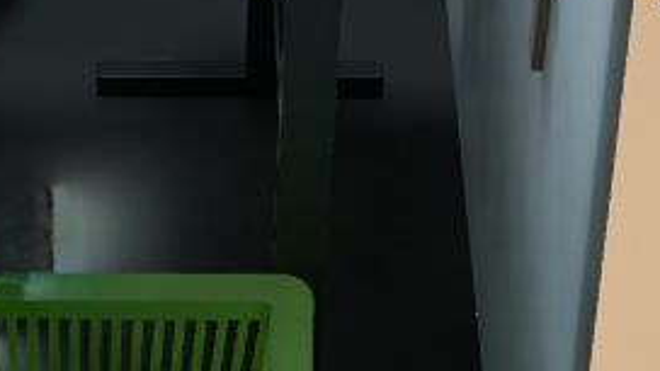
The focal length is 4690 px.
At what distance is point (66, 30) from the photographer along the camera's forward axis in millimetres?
5158

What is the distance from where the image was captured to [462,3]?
5032 mm

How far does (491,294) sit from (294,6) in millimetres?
558

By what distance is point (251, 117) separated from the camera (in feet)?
16.623

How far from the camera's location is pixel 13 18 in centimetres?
516.8

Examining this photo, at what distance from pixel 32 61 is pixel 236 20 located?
0.771ft

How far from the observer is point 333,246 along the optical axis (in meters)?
4.925

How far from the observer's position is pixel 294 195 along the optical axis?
4423 millimetres

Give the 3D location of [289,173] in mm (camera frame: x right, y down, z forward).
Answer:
(-38, -11, 4403)

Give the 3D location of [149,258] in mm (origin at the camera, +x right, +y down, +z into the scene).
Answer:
(-189, 76, 4899)

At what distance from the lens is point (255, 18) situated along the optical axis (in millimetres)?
5011

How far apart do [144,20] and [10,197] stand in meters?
0.321

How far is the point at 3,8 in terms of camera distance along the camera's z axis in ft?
16.993

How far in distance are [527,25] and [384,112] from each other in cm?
72.5

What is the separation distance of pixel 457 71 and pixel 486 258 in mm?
383

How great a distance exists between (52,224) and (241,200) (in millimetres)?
204

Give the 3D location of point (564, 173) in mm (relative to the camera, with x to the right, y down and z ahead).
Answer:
(204, -11, 4072)

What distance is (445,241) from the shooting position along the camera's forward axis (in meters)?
4.939
